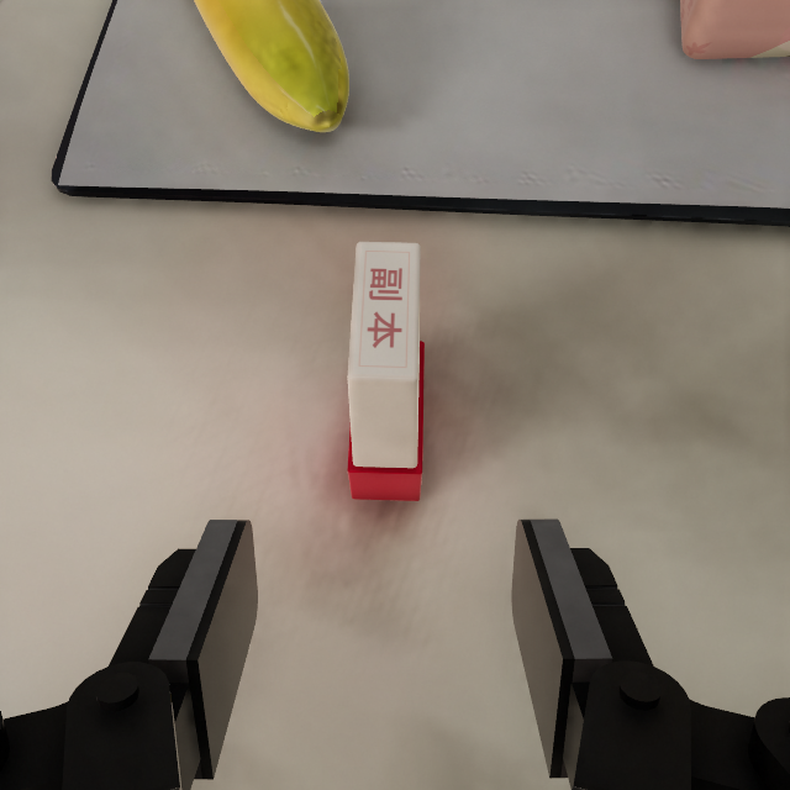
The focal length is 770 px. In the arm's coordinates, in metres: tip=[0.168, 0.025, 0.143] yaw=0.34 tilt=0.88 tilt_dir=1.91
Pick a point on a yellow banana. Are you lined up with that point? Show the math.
Yellow banana: at (299, 77)
Where the gripper would land, going straight down: (387, 631)
Offset right in the picture ≈ -0.026 m
Offset up in the picture ≈ 0.155 m
Picture right, in the arm's axes = (cos(yaw), sin(yaw)) = (cos(0.34), sin(0.34)) = (0.943, 0.333)
Picture up, in the arm's axes = (-sin(yaw), cos(yaw)) = (-0.333, 0.943)
Move = offset right × picture right + offset up × picture up = -0.026 × (0.943, 0.333) + 0.155 × (-0.333, 0.943) = (-0.076, 0.138) m
New position = tip + move = (0.168, 0.025) + (-0.076, 0.138) = (0.092, 0.163) m
Distance to move = √((-0.076)² + 0.138²) = 0.158 m
Lined up (within 0.02 m)? 0.158 ≥ 0.02, so no
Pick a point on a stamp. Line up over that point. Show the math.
Stamp: at (398, 375)
Where the gripper would land, going straight down: (387, 631)
Offset right in the picture ≈ 0.003 m
Offset up in the picture ≈ 0.036 m
Picture right, in the arm's axes = (cos(yaw), sin(yaw)) = (cos(0.34), sin(0.34)) = (0.943, 0.333)
Picture up, in the arm's axes = (-sin(yaw), cos(yaw)) = (-0.333, 0.943)
Move = offset right × picture right + offset up × picture up = 0.003 × (0.943, 0.333) + 0.036 × (-0.333, 0.943) = (-0.009, 0.035) m
New position = tip + move = (0.168, 0.025) + (-0.009, 0.035) = (0.159, 0.060) m
Distance to move = √((-0.009)² + 0.035²) = 0.036 m
Already lined up (within 0.02 m)? 0.036 ≥ 0.02, so no
